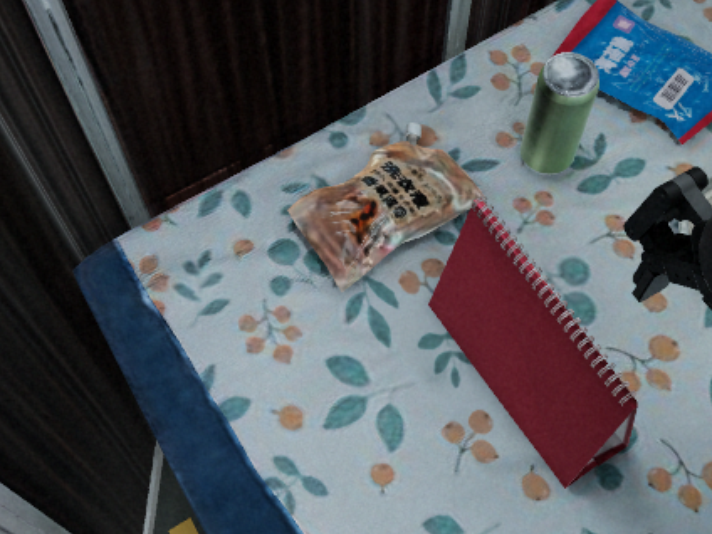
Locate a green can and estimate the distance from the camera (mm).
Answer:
(563,83), 860 mm

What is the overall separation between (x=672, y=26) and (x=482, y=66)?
21.8 cm

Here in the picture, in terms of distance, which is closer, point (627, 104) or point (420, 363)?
point (420, 363)

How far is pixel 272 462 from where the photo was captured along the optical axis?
0.839 metres

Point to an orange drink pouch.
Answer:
(376, 197)

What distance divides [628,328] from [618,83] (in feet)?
0.885

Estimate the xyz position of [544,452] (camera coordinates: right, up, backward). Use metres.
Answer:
(0.163, -0.160, -0.831)

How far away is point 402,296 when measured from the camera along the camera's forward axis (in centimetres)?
91.2

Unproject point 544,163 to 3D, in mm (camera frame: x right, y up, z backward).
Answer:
(188, 103, -948)

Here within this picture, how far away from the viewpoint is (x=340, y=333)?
89.4 cm

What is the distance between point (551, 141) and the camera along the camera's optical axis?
914mm

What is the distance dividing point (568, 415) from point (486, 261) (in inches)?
5.50

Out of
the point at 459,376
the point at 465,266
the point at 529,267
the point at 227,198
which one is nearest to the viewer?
the point at 529,267

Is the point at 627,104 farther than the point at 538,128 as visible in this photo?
Yes

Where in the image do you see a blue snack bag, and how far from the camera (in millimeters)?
(618, 44), 1010 millimeters

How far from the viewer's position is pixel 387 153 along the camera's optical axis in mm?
956

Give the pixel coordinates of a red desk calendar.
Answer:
(534, 383)

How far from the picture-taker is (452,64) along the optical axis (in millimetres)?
1036

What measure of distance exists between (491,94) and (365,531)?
480 millimetres

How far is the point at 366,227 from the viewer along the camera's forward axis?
0.908m

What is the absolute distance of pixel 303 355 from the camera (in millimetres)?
884
